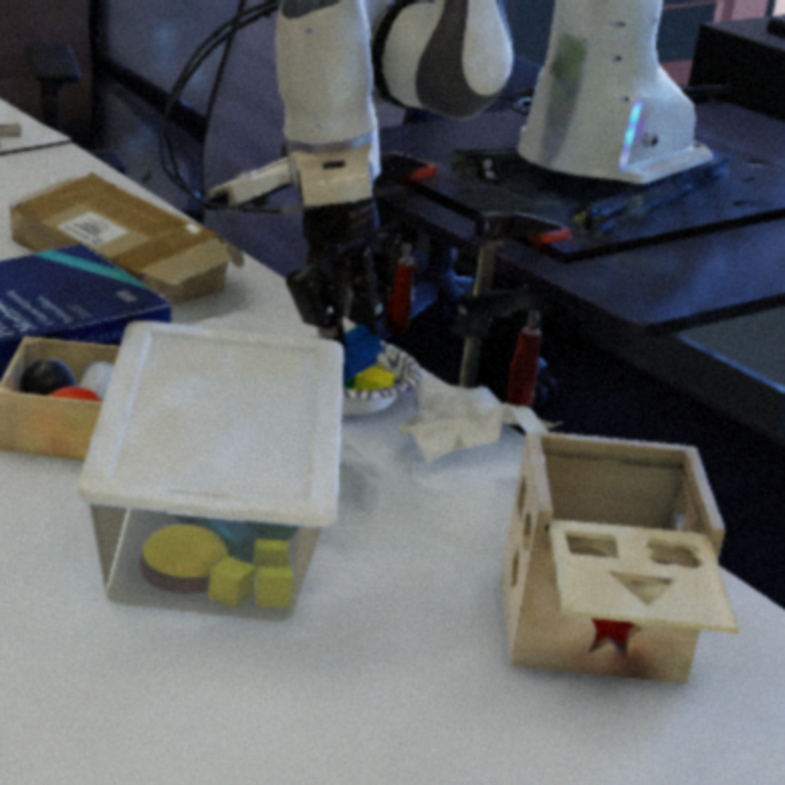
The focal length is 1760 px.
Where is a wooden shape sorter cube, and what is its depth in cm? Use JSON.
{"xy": [654, 491], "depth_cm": 147.4}
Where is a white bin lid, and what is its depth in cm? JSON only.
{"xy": [257, 390], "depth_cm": 156.4}
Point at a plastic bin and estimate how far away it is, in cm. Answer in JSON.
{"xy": [134, 566], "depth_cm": 142.7}
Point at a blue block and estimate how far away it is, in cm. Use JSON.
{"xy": [372, 346], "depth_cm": 175.5}
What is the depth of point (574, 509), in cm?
148.8
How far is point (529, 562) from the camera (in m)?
1.371
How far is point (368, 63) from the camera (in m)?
1.612
